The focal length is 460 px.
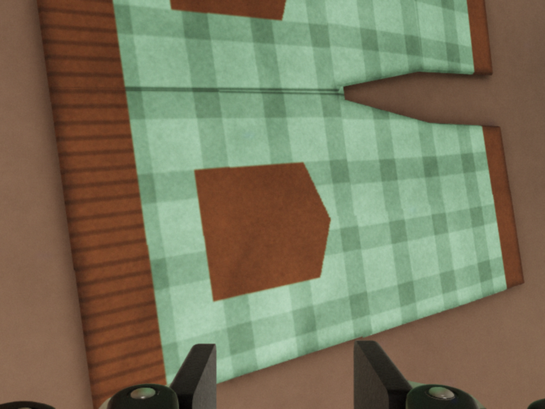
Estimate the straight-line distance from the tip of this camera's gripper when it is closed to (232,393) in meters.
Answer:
0.12

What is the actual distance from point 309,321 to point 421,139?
148 mm

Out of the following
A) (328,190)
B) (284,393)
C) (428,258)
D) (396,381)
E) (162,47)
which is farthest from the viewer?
(428,258)

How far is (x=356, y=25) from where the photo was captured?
294 millimetres

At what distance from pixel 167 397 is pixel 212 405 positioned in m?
0.04

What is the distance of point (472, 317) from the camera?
33.5 cm

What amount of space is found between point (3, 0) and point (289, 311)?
0.20m

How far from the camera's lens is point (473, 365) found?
33.1 centimetres

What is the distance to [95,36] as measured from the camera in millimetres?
212

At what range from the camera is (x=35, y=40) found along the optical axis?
203 mm

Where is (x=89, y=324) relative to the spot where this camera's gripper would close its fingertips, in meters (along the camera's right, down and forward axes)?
(-0.082, 0.005, 0.074)

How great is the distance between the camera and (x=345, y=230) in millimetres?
275

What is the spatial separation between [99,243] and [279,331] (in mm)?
104

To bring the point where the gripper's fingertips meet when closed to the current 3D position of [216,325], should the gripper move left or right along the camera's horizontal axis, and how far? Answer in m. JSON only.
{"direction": "left", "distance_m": 0.031}

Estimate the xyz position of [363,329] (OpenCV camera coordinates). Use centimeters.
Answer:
(5.4, 7.5, 27.6)

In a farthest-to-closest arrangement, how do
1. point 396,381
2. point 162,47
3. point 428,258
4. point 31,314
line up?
point 428,258
point 162,47
point 31,314
point 396,381

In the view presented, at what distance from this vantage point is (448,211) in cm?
32.4

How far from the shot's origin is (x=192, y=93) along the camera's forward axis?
23.3 cm

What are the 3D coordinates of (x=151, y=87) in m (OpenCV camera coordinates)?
(-0.058, -0.056, 0.223)

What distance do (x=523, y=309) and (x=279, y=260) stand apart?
232 millimetres

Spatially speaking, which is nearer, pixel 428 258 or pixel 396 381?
pixel 396 381

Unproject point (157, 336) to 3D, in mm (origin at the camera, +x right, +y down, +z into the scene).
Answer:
(-53, 61, 214)

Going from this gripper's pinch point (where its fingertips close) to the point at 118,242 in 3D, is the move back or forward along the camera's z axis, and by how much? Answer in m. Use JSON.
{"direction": "forward", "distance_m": 0.083}

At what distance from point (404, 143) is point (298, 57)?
93 millimetres

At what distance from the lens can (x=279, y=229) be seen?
0.25m

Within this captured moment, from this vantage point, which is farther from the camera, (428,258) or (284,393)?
(428,258)

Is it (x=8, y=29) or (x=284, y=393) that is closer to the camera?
(x=8, y=29)
